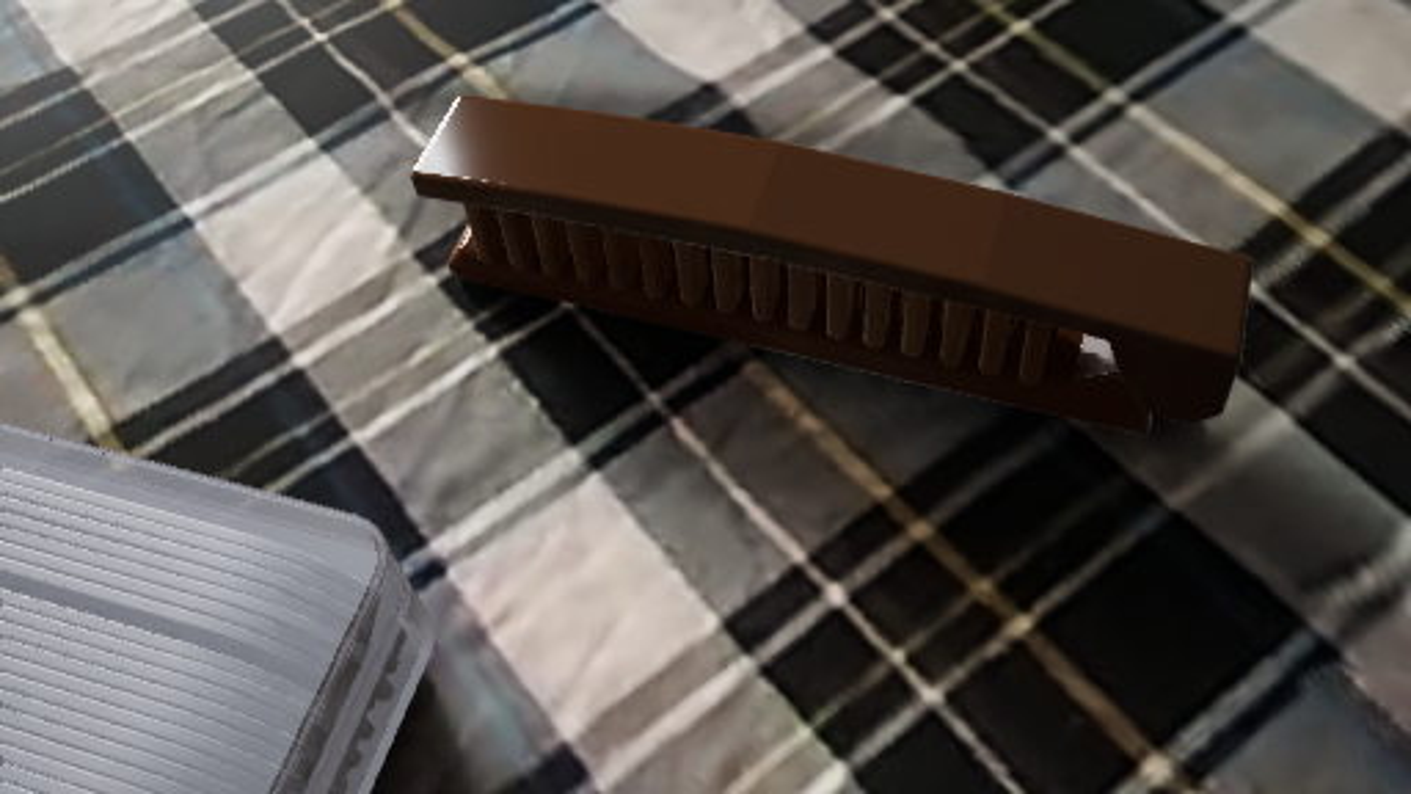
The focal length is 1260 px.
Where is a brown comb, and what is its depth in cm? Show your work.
Pixel: (1048, 282)
Edges: (416, 163), (1242, 352)
Size in the image = √((1242 − 416)² + (352 − 163)²) = 847 px
Actual size ≈ 9.3 cm
Depth = focal length × actual size / size in the image = 1260 × 9.3 / 847 = 13.8 cm
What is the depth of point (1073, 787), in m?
0.127
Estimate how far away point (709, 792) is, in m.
0.129
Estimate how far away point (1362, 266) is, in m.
0.161
